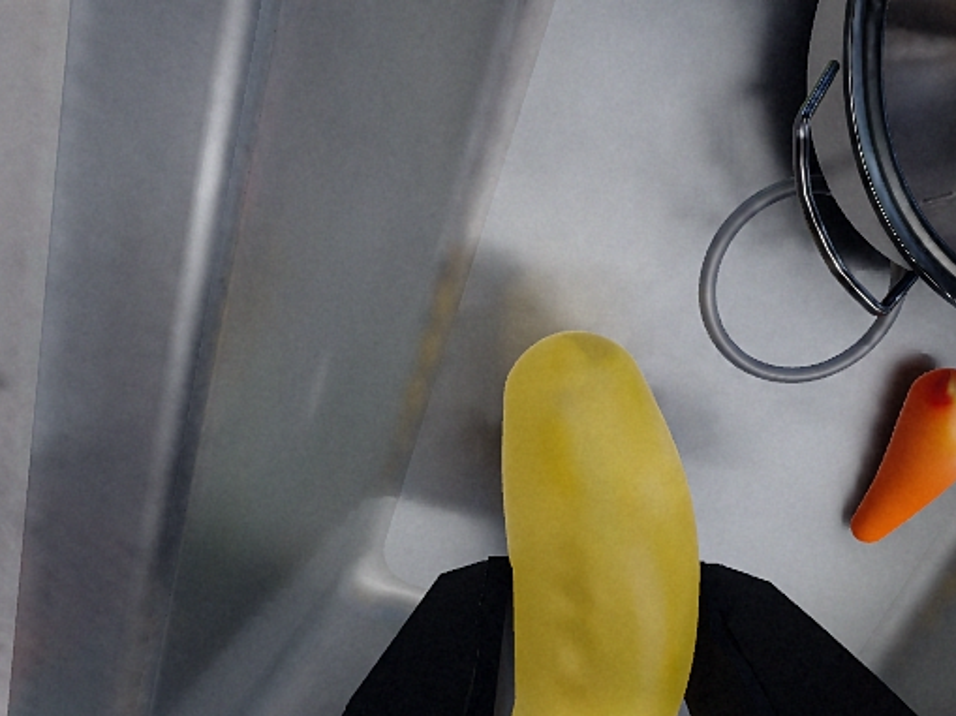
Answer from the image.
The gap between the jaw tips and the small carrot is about 0.081m.
